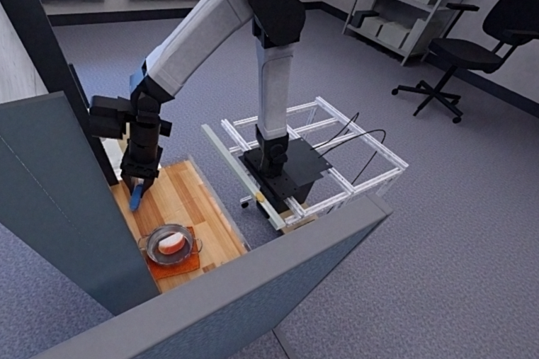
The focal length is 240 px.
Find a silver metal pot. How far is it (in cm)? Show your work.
Location: (151, 242)
Endpoints: (150, 257), (190, 231)
Apparent span = √((190 − 150)² + (257 − 231)²) = 48 px
Real span ≈ 9.8 cm
Distance = focal length × real span / apparent span = 240 × 9.8 / 48 = 49.0 cm
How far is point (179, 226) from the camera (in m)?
0.55
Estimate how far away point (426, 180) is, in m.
1.69
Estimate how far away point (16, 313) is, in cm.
97.1
